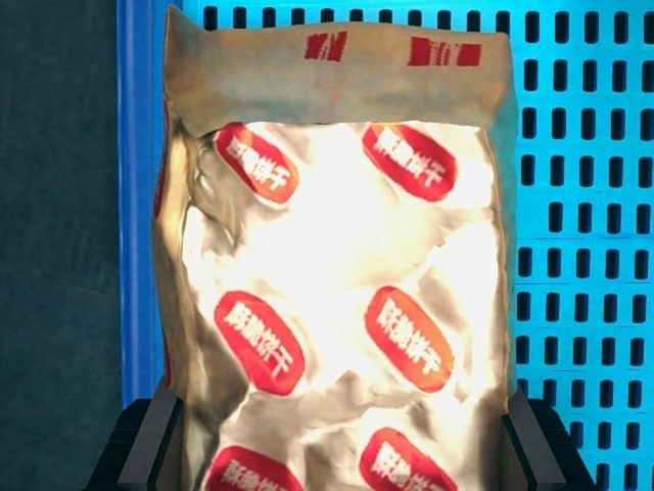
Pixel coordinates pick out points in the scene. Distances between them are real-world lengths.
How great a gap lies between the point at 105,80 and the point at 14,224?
70mm

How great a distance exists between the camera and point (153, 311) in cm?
18.9

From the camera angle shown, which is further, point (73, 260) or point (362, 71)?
point (73, 260)

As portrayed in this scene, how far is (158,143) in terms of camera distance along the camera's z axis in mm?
183

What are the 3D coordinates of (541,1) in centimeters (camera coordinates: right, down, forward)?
(5.4, -6.2, 17.8)

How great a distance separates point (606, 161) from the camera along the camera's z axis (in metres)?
0.18

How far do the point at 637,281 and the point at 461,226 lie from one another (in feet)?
0.24

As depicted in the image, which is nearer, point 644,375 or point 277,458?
point 277,458

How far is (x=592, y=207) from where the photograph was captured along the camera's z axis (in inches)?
7.12

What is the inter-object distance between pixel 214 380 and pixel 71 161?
0.586 feet

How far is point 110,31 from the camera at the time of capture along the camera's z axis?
0.28 meters

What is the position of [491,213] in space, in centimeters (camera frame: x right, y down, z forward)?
(3.1, -0.6, 13.3)

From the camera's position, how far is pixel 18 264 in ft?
0.95

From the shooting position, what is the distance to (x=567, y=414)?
0.612 feet

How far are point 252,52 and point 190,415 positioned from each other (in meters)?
0.08

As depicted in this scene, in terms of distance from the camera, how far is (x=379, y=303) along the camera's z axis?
0.14 metres

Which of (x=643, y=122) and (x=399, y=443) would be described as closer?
(x=399, y=443)
